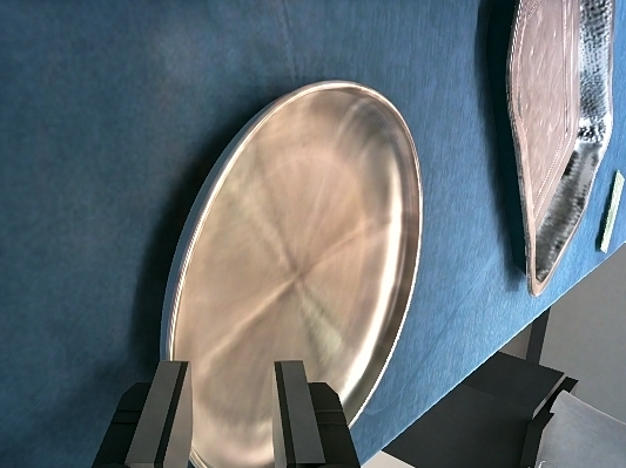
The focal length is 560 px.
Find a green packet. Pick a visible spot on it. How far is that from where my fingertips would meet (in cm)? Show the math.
Where the fingertips would meet: at (230, 412), depth: about 12.6 cm
Green packet: at (605, 242), depth: about 67.9 cm
Forward = object depth - fingertip depth = 67.9 - 12.6 = 55.3 cm
Right of the fingertips: about 43.9 cm
Down from the fingertips: about -3.1 cm
Straight-line distance = sqrt(forward^2 + right^2 + down^2) = sqrt(55.3^2 + 43.9^2 + (-3.1)^2) = 70.7 cm
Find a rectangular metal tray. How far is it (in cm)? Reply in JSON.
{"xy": [530, 47], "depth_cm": 33.1}
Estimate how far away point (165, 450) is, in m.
0.10
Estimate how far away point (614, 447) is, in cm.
58.5
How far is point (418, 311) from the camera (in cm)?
28.8
